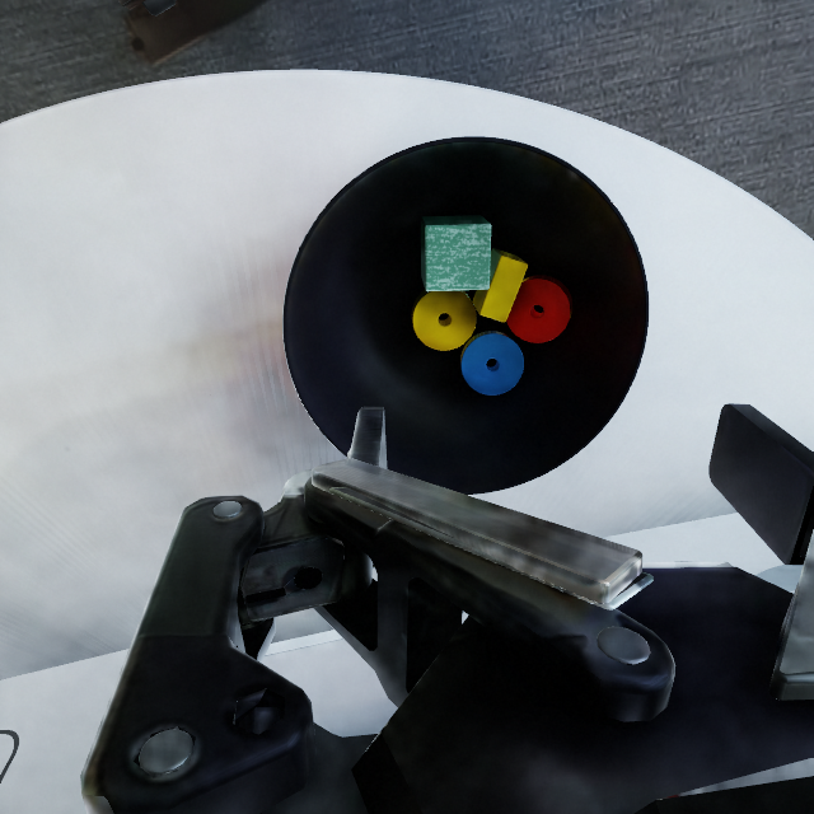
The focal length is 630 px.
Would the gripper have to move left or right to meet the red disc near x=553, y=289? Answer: right
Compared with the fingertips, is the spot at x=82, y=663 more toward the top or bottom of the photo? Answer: bottom
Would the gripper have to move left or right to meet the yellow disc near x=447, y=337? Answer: left
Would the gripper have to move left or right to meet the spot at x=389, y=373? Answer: left
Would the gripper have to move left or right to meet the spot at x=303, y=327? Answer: left
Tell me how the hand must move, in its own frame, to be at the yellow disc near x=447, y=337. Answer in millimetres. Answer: 13 mm to the left; 30 mm down; 176 mm forward
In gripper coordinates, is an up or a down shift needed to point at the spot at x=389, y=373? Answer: down
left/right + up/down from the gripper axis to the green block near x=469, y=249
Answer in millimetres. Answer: 4 mm to the left; 20 mm up
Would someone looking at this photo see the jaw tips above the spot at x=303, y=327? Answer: no
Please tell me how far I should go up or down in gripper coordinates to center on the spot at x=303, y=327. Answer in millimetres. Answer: 17 mm down
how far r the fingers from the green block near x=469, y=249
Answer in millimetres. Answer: 159 mm
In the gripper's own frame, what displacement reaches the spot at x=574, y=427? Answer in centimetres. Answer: 5.3 cm to the right; 7.0 cm down; 14.3 cm forward
